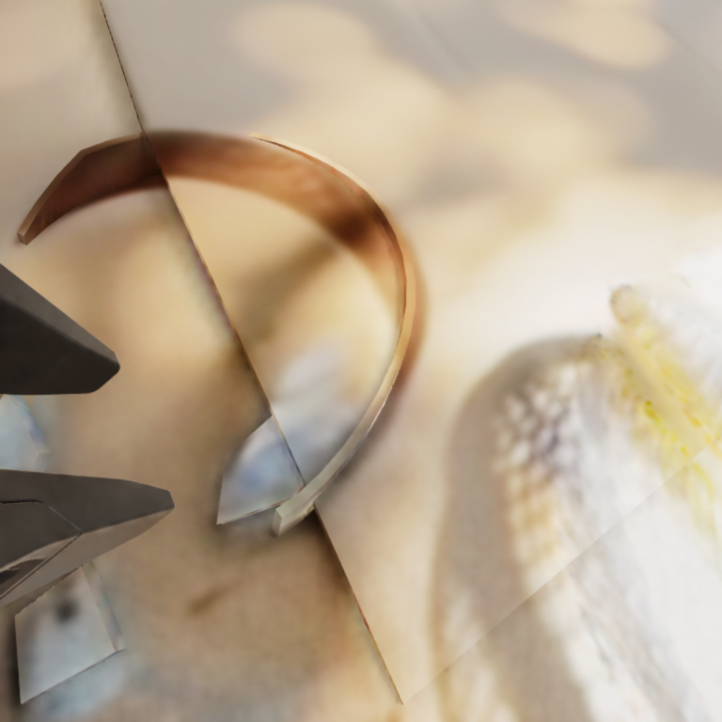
[INFO] the pale grey angular fragment at (72, 607) → the thin curved strip at (285, 517) length: 5.7 cm.
[INFO] farther from lens, the spot at (260, 675) or the spot at (560, 112): The spot at (560, 112).
[INFO] nearest pick (the spot at (670, 397), the pale grey angular fragment at (72, 607)): The pale grey angular fragment at (72, 607).
[INFO] distance from the spot at (526, 186) to the spot at (670, 397): 10.0 cm.
[INFO] further back: the spot at (435, 420) or the thin curved strip at (285, 517): The spot at (435, 420).
[INFO] distant one of the spot at (203, 659), the spot at (516, 112): The spot at (516, 112).
